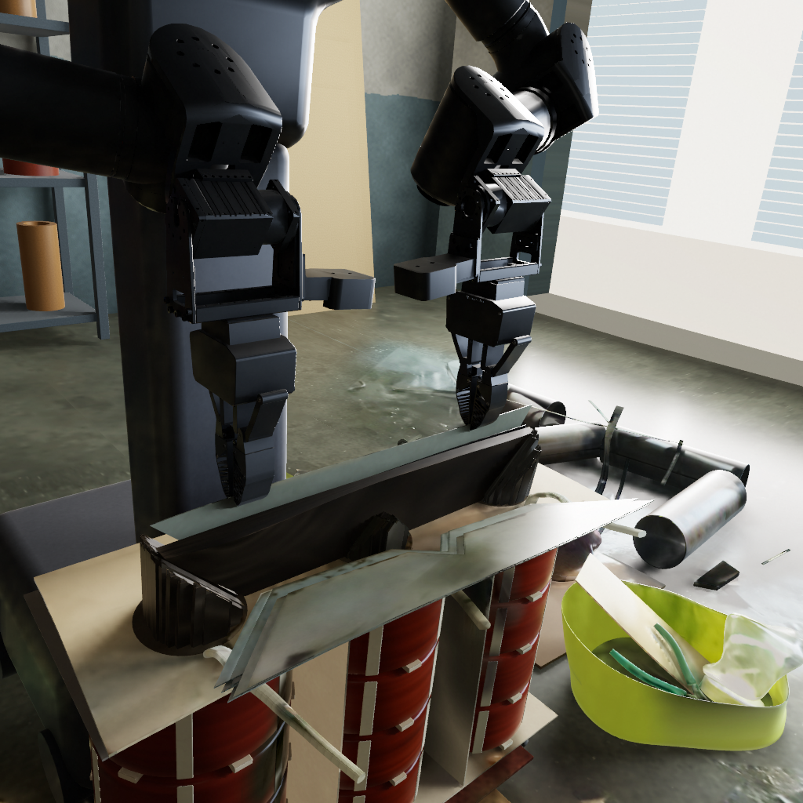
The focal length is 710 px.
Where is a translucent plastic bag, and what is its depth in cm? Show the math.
Location: (755, 674)
Endpoints: (738, 695), (771, 625)
Apparent size = √((771 - 738)² + (695 - 625)²) = 77 px
Actual size ≈ 11.9 cm
Distance from the camera = focal length × actual size / apparent size = 710 × 11.9 / 77 = 109.7 cm
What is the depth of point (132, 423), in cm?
88.9
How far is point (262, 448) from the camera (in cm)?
58.8
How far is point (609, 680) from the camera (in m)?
1.083
